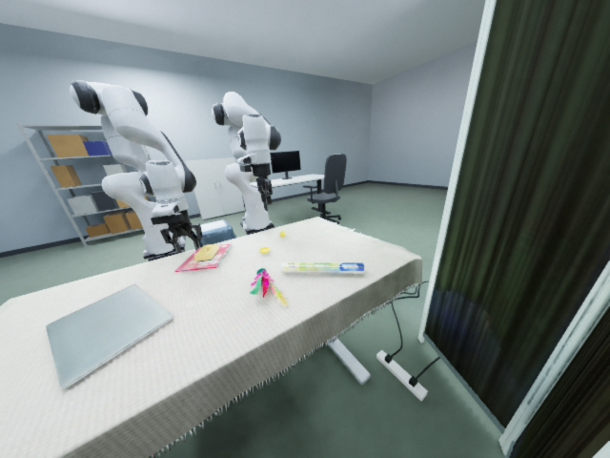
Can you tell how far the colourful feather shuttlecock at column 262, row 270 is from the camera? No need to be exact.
0.69 m
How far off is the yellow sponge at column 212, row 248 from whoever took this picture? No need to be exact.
0.87 m
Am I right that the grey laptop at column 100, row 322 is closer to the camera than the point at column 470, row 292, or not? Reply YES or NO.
YES
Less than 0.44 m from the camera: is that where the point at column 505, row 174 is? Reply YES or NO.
NO
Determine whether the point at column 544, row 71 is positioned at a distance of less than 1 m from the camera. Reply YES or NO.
YES
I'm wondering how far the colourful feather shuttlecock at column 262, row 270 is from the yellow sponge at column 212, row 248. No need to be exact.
0.33 m
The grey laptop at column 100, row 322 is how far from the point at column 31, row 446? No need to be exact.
0.27 m
